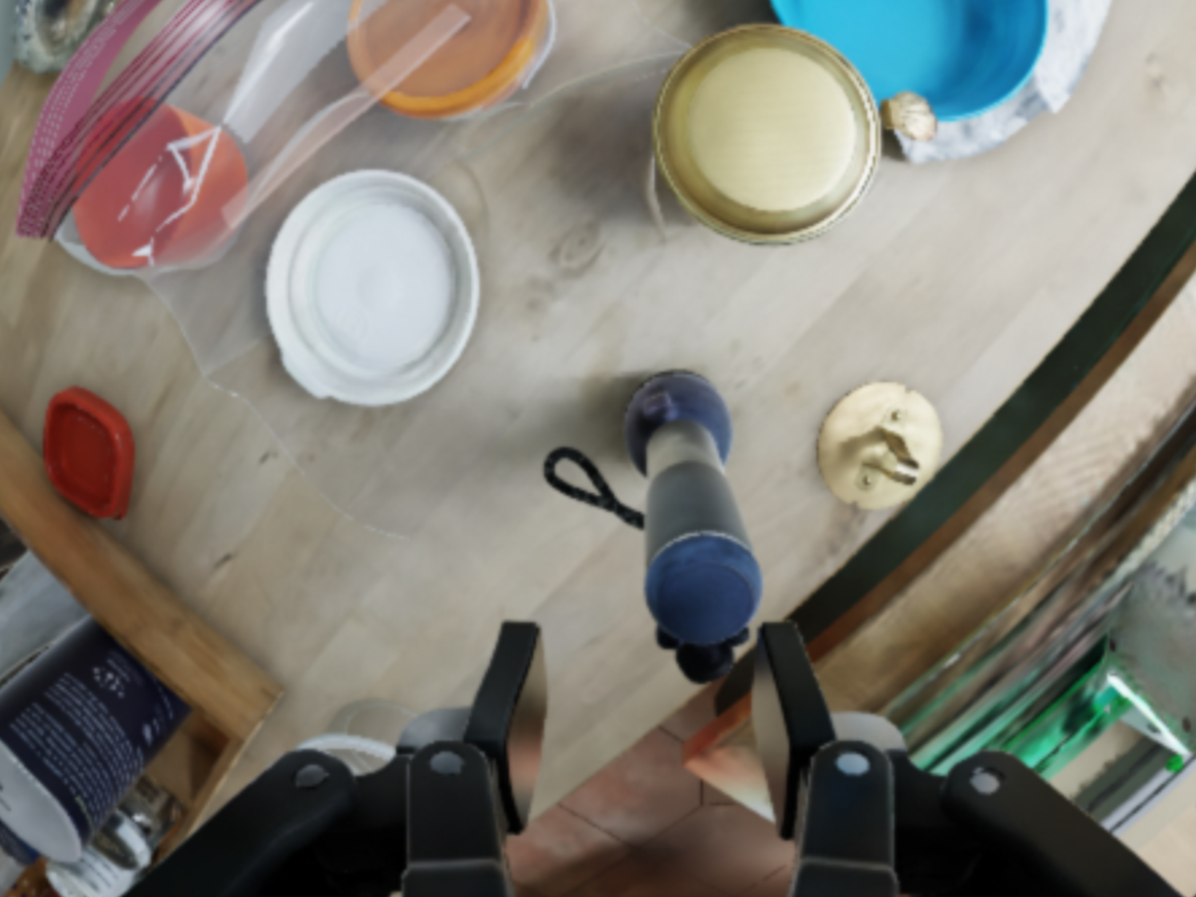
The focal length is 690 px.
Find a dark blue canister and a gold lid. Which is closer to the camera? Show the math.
Dark blue canister: pixel (103, 712), depth: about 24.0 cm
Gold lid: pixel (868, 445), depth: about 29.3 cm
Depths: 24.0 < 29.3
Answer: dark blue canister
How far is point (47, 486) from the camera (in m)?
0.29
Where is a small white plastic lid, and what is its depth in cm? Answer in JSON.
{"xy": [356, 238], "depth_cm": 26.8}
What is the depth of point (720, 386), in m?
0.29
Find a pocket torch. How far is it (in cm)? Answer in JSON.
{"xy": [685, 548], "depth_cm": 14.6}
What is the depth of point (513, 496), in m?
0.30
